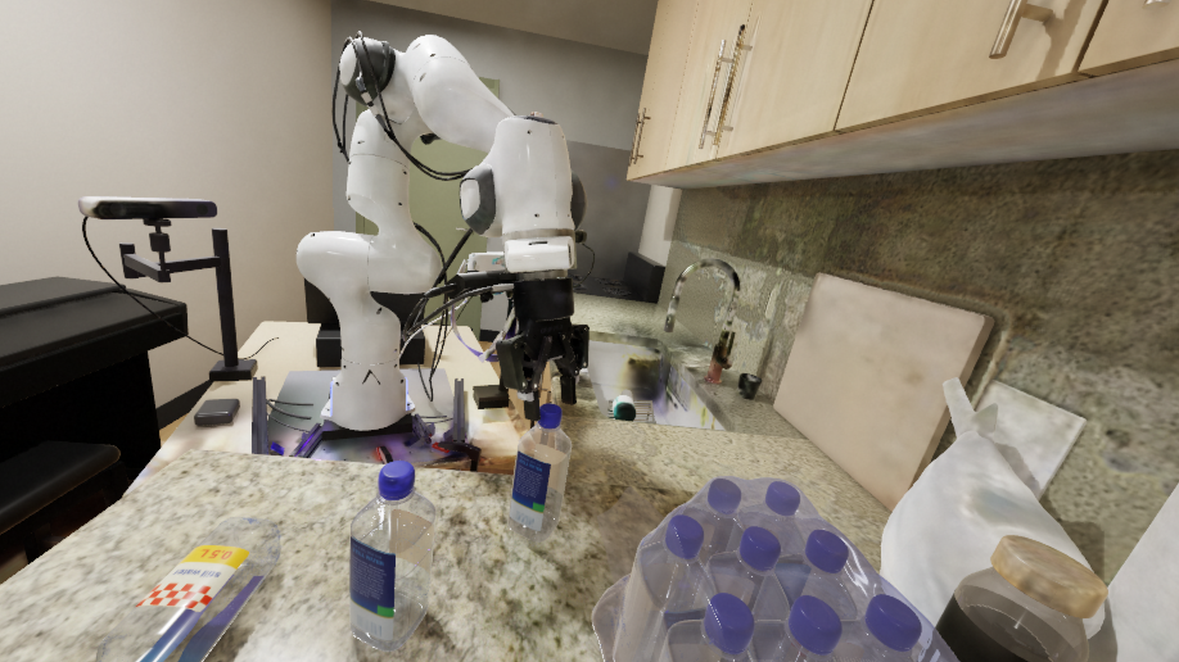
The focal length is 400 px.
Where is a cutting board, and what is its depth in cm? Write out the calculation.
Location: (907, 350)
Edges: (848, 474), (906, 295)
Size in the image = sqrt((906 - 848)**2 + (474 - 295)**2) = 188 px
Actual size ~ 36.3 cm
Depth = focal length * actual size / size in the image = 400 * 36.3 / 188 = 77.2 cm
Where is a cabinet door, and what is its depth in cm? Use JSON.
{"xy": [776, 64], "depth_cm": 76.2}
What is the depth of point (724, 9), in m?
1.03
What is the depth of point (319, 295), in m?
1.18
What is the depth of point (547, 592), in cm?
46.6
